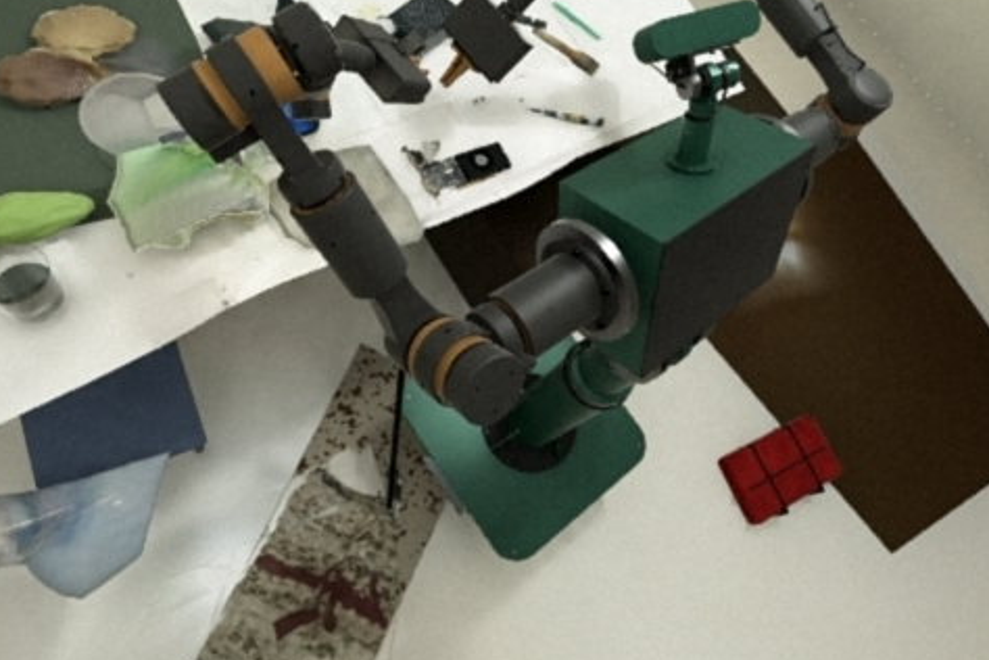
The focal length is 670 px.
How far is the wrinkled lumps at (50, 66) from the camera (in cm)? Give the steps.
Real size ≈ 22.0 cm
Endpoints: (16, 101), (108, 9)
Apparent size = √((108 - 16)² + (101 - 9)²) = 130 px
Depth = focal length × real size / apparent size = 670 × 22.0 / 130 = 113.4 cm
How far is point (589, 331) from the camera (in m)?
0.885
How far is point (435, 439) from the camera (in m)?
1.586
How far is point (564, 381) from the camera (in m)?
1.284
